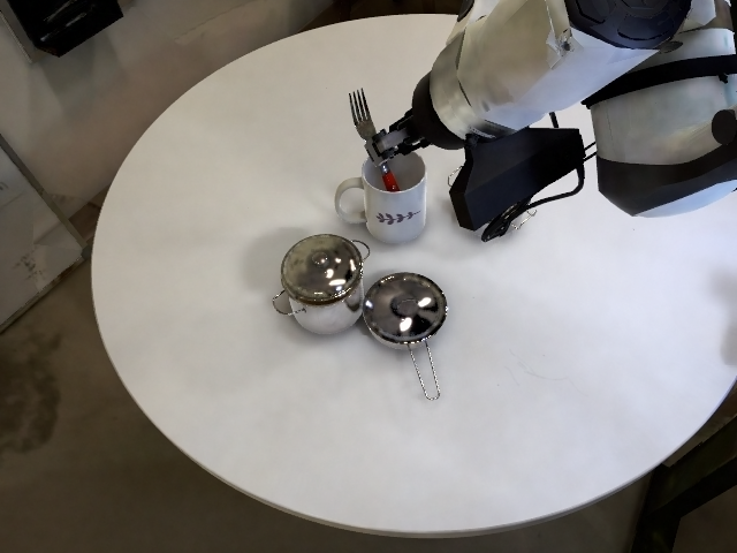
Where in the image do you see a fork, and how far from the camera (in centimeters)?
(365,126), 71.0 centimeters

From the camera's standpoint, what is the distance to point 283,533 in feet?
4.086

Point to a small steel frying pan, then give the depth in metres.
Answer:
[399, 346], 0.653 metres

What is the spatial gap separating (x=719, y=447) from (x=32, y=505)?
4.686ft

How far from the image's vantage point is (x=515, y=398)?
0.622 meters

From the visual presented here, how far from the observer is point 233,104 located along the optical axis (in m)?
0.950

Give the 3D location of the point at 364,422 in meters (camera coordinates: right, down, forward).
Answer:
(-0.004, 0.159, 0.617)

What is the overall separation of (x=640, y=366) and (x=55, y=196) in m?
1.596

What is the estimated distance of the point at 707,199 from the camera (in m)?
0.381

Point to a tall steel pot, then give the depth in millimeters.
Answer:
(334, 315), 646 millimeters

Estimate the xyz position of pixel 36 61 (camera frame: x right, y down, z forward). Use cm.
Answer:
(-82.3, -53.2, 140.2)

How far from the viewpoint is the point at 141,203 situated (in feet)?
2.721

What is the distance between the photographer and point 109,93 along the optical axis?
1.631m

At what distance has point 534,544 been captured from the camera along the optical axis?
120.3 centimetres

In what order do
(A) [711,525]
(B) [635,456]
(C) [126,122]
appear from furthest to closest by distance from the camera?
(C) [126,122] → (A) [711,525] → (B) [635,456]

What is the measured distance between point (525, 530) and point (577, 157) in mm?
980

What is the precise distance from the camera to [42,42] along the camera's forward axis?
1.383 m

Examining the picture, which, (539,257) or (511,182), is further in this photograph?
(539,257)

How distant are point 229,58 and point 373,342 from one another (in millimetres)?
1610

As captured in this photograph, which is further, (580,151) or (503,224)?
(503,224)
